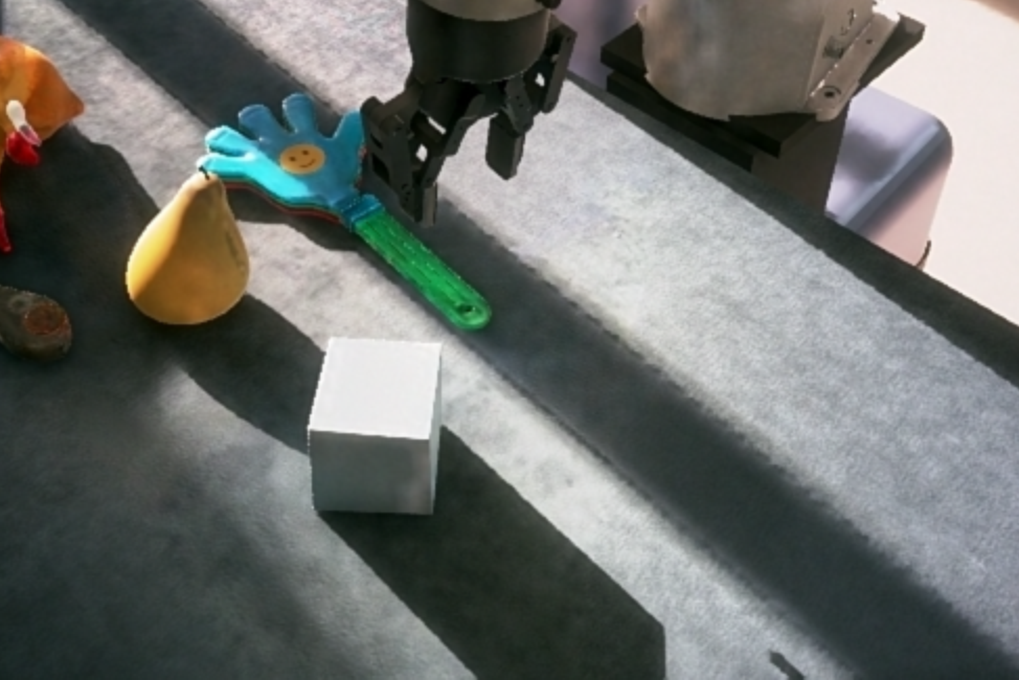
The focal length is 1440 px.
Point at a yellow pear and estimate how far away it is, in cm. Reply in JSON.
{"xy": [191, 262], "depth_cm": 89.4}
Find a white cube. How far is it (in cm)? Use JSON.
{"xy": [392, 442], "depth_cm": 78.3}
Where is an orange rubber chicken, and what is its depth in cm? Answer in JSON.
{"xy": [30, 84], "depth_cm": 101.0}
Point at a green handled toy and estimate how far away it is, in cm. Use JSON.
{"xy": [260, 162], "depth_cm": 101.6}
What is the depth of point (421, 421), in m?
0.788
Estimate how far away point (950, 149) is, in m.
1.628
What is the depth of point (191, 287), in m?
0.898
